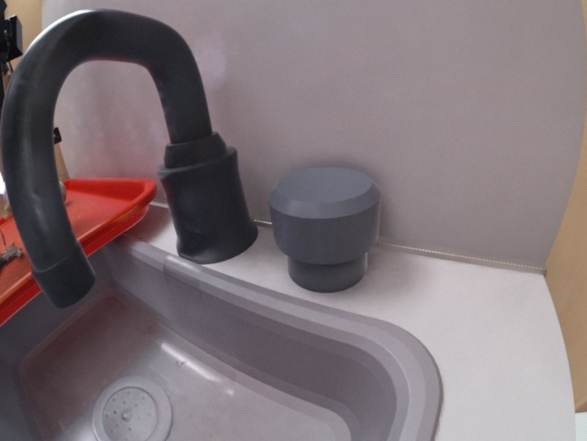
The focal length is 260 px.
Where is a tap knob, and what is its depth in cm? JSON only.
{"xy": [305, 228], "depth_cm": 9.1}
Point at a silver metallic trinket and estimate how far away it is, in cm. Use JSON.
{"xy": [8, 253], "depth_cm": 14.3}
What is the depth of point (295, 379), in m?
0.11
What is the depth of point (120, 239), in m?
0.16
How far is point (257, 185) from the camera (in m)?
0.16
